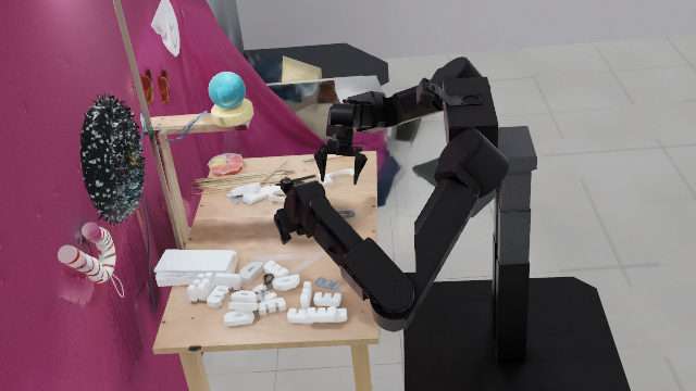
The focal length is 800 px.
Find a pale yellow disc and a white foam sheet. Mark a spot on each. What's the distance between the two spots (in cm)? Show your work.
Pale yellow disc: pixel (216, 112), depth: about 195.4 cm
White foam sheet: pixel (179, 260), depth: about 203.8 cm
Gap in the image plane: about 38.2 cm
Depth gap = 203.8 - 195.4 = 8.4 cm
Distance = sqrt(gap in the image plane^2 + depth gap^2) = sqrt(38.2^2 + 8.4^2) = 39.1 cm
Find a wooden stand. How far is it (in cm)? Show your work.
Position in the image: (171, 191)
Opposite edges: (144, 125), (194, 114)
Size in the image = sqrt((194 - 144)^2 + (125 - 114)^2) = 51 px
Real size: about 13.3 cm
Distance from the camera = focal length * real size / size in the image = 800 * 13.3 / 51 = 208.6 cm
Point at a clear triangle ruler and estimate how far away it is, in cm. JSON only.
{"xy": [313, 257], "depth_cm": 206.0}
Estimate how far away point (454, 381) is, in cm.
223.0
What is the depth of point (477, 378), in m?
2.233
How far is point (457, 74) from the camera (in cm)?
204.0
